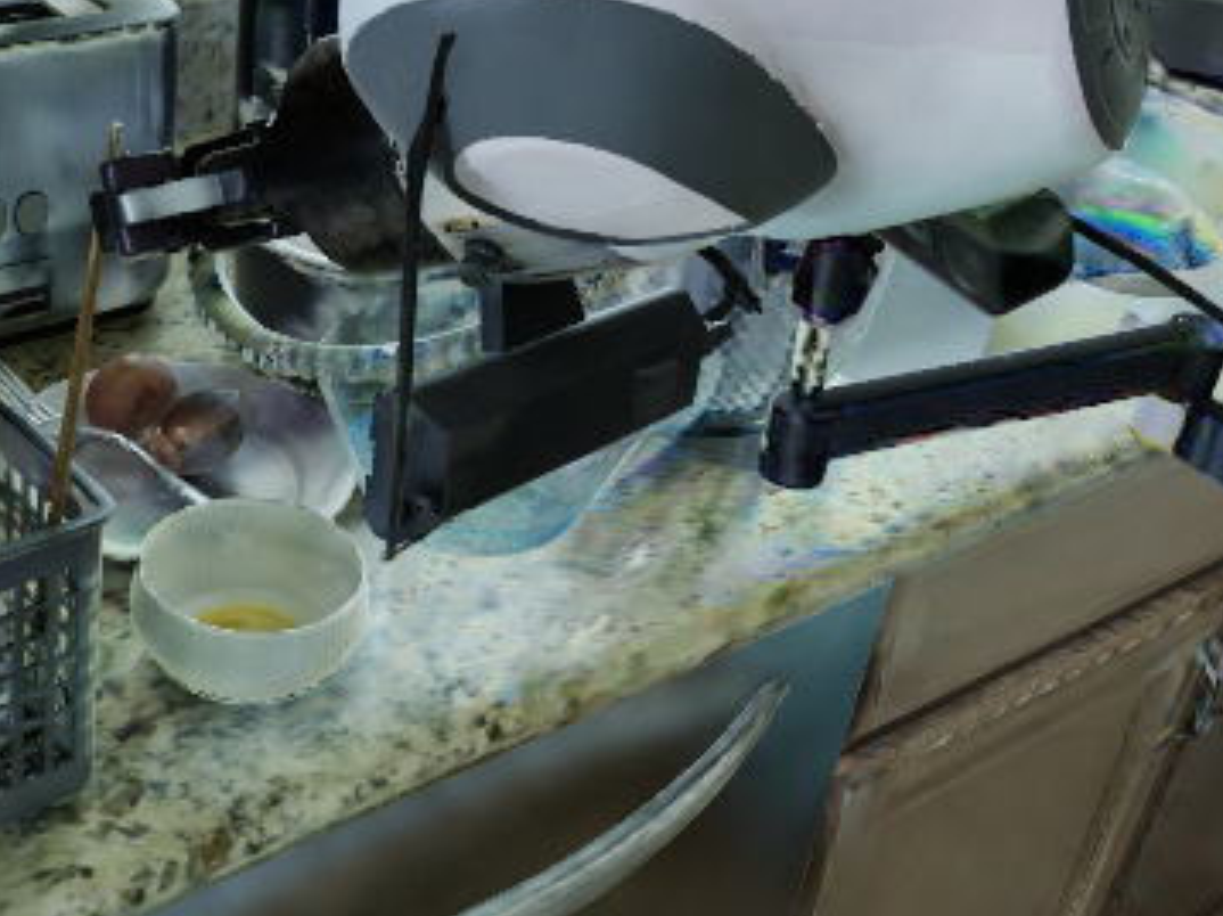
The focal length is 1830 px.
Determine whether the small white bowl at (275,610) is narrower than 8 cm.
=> no
